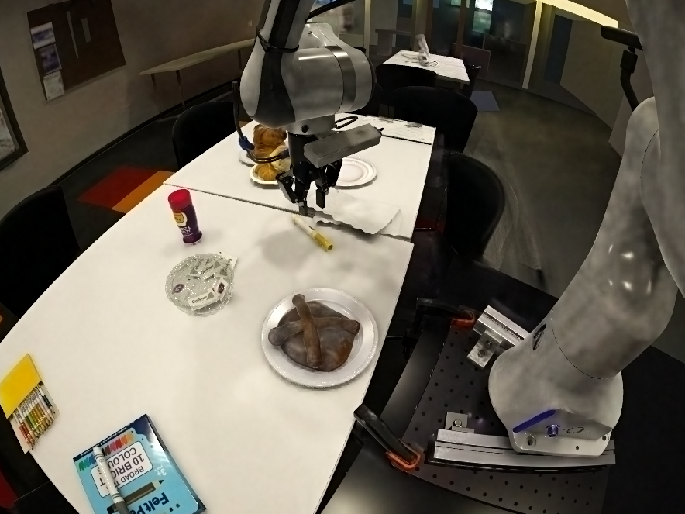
Q1. How much distance lies between the colored pencil pack near [18, 379] and the dark brown bread near [299, 332], point to point? Use a full sentence.
A1. As the crow flies, the colored pencil pack near [18, 379] to the dark brown bread near [299, 332] is 59 cm.

Q2. Depth ordering question: point [138, 456] in front of the white torn sheet near [388, 214] relative to the camera? (yes/no)
A2. yes

Q3. Of the dark brown bread near [299, 332] and point [508, 504], which is a longer way from the camera? Use a full sentence.
A3. From the camera's viewpoint, the farther of the dark brown bread near [299, 332] and point [508, 504] is the dark brown bread near [299, 332].

Q4. Depth of the colored pencil pack near [18, 379] from the viewer? Use a full sentence.
A4. In this image, the depth of the colored pencil pack near [18, 379] is roughly 35 cm.

Q5. Is the separation between the clear round glassware near [189, 290] and the camera under 77 cm? (yes/no)
A5. yes

